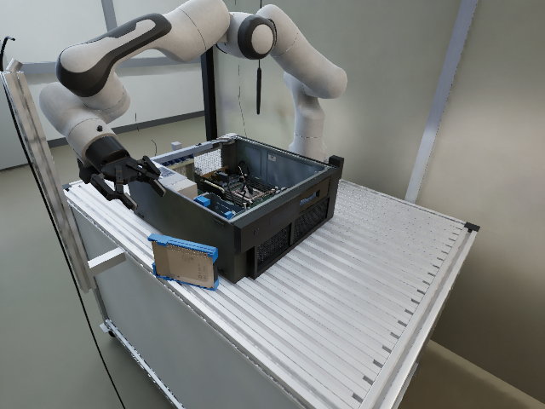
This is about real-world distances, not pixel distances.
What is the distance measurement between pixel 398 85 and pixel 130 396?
5.392 feet

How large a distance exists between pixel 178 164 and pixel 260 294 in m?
0.513

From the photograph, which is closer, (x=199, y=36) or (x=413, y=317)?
(x=413, y=317)

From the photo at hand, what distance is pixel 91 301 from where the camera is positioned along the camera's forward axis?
1.698 m

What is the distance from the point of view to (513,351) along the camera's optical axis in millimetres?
1257

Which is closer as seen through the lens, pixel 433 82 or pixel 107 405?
pixel 433 82

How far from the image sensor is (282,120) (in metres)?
1.607

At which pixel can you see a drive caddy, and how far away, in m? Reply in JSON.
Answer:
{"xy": [177, 267], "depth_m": 0.695}

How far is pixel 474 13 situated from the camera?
96.1cm

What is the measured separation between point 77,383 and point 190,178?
1.041m

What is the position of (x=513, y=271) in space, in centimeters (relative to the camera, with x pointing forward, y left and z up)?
(115.0, -89.9, -24.9)

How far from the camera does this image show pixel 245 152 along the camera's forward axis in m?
1.134

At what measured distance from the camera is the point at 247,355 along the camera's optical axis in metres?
0.600

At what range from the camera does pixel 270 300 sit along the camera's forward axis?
2.245ft

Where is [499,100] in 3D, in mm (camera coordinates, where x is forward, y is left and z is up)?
(999, -733, 334)

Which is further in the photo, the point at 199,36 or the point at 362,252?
the point at 362,252

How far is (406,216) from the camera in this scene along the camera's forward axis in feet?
3.354

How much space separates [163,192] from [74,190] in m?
0.596
